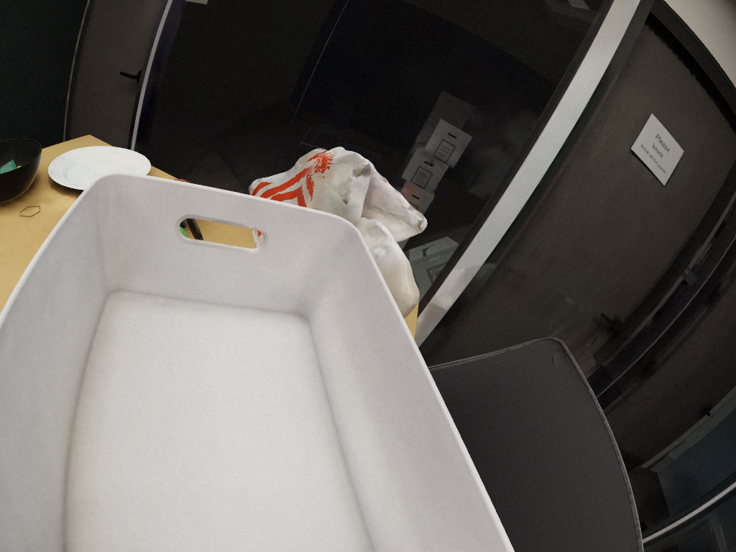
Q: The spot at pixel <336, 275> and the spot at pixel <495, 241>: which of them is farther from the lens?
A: The spot at pixel <495, 241>
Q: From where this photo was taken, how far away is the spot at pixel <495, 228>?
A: 1334mm
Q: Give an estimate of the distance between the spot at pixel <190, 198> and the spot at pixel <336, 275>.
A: 188mm
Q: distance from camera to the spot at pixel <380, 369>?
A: 276mm
